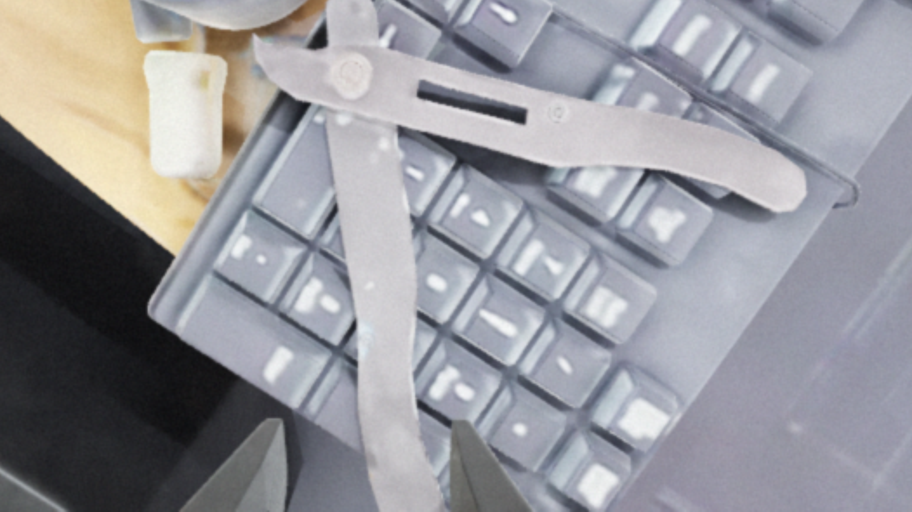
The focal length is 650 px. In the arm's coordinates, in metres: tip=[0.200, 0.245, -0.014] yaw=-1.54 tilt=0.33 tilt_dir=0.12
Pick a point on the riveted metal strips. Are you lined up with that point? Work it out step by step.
Riveted metal strips: pixel (389, 297)
Where the gripper would land: (379, 369)
Gap right in the image ≈ 0.003 m
Gap up in the image ≈ 0.018 m
Image right, in the arm's axes = (cos(yaw), sin(yaw)) = (cos(-1.54), sin(-1.54)) = (0.031, -1.000)
Image up, in the arm's axes = (-sin(yaw), cos(yaw)) = (1.000, 0.031)
Move = gap right * image right + gap up * image up = 0.003 * (0.031, -1.000) + 0.018 * (1.000, 0.031) = (0.018, -0.002) m
Target = tip + move = (0.200, 0.245) + (0.018, -0.002) = (0.218, 0.243) m
Distance to move = sqrt(0.018^2 + (-0.002)^2) = 0.018 m
Lined up (within 0.02 m)? 0.018 < 0.02, so yes
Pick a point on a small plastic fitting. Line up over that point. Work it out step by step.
Small plastic fitting: pixel (197, 151)
Where the gripper would land: (379, 369)
Gap right in the image ≈ -0.046 m
Gap up in the image ≈ 0.051 m
Image right, in the arm's axes = (cos(yaw), sin(yaw)) = (cos(-1.54), sin(-1.54)) = (0.031, -1.000)
Image up, in the arm's axes = (-sin(yaw), cos(yaw)) = (1.000, 0.031)
Move = gap right * image right + gap up * image up = -0.046 * (0.031, -1.000) + 0.051 * (1.000, 0.031) = (0.050, 0.048) m
Target = tip + move = (0.200, 0.245) + (0.050, 0.048) = (0.250, 0.293) m
Distance to move = sqrt(0.050^2 + 0.048^2) = 0.069 m
Lined up already (within 0.02 m)? 0.069 >= 0.02, so no
